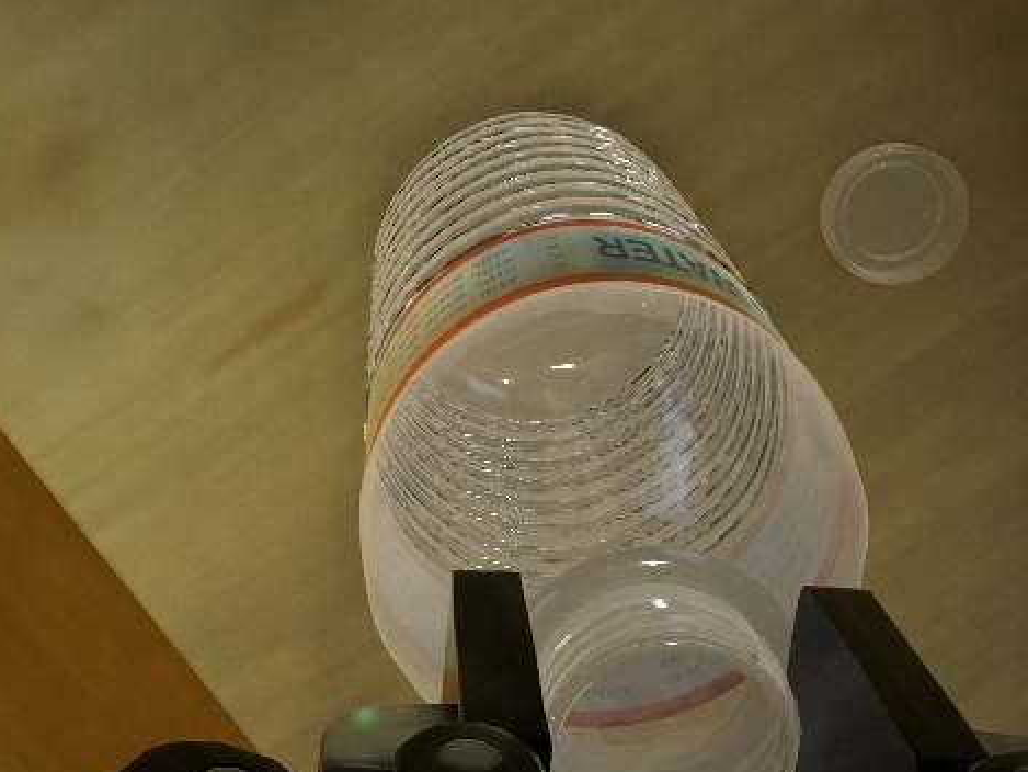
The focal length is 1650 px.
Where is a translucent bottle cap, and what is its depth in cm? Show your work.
Location: (895, 240)
Edge pixels: (820, 213), (968, 213)
Apparent size = 968 - 820 = 148 px
Real size ≈ 3.0 cm
Distance from the camera = focal length * real size / apparent size = 1650 * 3.0 / 148 = 33.4 cm
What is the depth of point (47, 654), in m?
1.39
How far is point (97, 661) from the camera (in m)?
1.39
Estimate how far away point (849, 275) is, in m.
0.36
